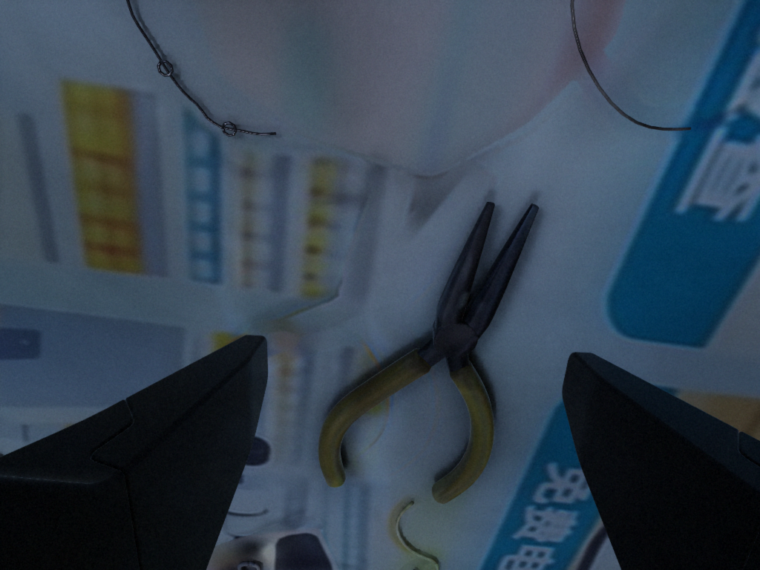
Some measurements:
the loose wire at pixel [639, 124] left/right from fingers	right 5.9 centimetres
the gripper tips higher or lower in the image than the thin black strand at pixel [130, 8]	lower
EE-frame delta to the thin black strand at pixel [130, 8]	left 6.7 centimetres, up 6.9 centimetres, forward 4.6 centimetres
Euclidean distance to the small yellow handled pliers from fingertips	6.2 centimetres
